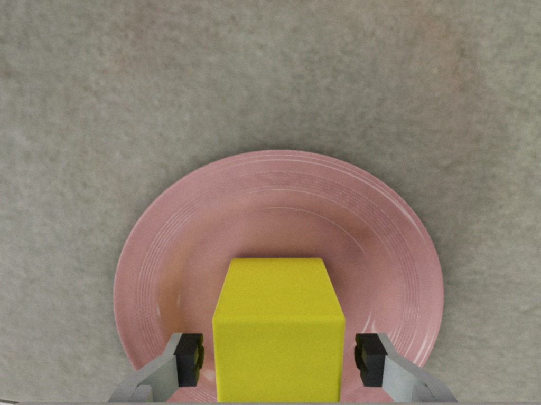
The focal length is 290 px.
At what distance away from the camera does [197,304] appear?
19.4 cm

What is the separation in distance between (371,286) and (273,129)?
120 mm

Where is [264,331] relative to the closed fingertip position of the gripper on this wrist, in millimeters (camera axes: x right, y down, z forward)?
(-7, -16, -24)

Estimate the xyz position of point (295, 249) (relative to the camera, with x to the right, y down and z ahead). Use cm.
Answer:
(1.6, 3.0, 18.6)

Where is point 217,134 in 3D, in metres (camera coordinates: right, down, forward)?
(-0.032, -0.041, 0.173)

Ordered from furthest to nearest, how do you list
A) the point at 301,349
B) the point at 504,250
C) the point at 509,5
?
the point at 504,250 > the point at 509,5 > the point at 301,349

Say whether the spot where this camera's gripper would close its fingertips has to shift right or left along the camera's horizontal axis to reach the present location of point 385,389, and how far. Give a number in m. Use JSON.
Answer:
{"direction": "right", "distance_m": 0.048}

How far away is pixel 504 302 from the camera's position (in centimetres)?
19.9

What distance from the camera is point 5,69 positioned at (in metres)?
0.17

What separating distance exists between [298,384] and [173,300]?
0.316ft

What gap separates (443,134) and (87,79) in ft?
0.70

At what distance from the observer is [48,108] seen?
17.0 centimetres

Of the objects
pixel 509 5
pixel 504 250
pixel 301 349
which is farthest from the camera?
pixel 504 250

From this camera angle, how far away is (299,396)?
13.5 centimetres

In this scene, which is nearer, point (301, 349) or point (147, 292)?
point (301, 349)

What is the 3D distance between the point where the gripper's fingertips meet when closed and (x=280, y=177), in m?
0.09

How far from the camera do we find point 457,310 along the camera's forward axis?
0.657 feet

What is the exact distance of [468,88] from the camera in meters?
0.17

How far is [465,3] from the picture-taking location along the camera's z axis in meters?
0.16

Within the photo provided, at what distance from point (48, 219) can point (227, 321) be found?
145 millimetres

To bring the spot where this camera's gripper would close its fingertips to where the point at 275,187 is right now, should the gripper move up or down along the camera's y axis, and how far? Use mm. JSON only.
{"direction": "up", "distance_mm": 82}

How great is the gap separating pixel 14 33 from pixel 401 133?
22.9 centimetres

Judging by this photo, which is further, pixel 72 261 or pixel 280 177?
pixel 72 261

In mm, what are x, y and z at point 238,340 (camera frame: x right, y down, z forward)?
(-14, 62, 127)

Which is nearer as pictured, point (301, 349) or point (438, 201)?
point (301, 349)

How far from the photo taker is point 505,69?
0.538ft

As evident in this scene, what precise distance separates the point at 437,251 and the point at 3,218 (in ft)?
0.93
